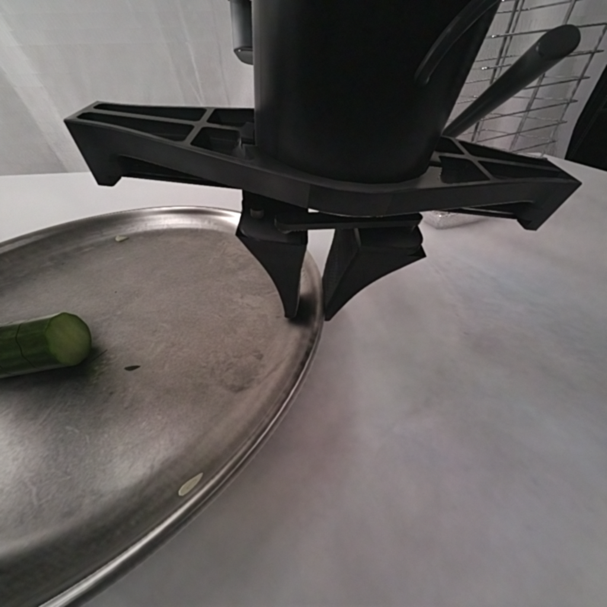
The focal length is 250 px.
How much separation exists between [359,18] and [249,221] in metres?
0.056

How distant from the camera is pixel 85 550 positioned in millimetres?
74

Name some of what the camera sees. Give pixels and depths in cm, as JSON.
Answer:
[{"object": "cucumber slice", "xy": [35, 338], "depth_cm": 11.1}, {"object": "silver wire holder", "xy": [582, 77], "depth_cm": 25.9}]

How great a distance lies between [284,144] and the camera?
0.215ft

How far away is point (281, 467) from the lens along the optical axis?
124 mm

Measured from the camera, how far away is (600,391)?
15.1 centimetres

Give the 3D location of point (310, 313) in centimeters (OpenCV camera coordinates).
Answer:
(0.4, 0.6, 13.6)

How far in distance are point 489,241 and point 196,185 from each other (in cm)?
46.6

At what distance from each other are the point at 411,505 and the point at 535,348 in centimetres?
14.2

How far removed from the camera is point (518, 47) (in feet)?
1.705

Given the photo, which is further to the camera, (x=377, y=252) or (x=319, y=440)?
(x=319, y=440)

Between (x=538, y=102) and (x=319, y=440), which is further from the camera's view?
(x=538, y=102)

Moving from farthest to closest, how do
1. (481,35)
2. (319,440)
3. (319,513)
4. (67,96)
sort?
(67,96)
(319,440)
(319,513)
(481,35)

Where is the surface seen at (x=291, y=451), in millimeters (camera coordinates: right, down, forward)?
(-6, 77, 129)

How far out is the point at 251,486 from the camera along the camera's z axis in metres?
0.119

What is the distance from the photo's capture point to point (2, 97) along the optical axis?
1.757 feet

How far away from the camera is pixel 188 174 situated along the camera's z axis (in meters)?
0.090

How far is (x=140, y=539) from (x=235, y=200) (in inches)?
16.12
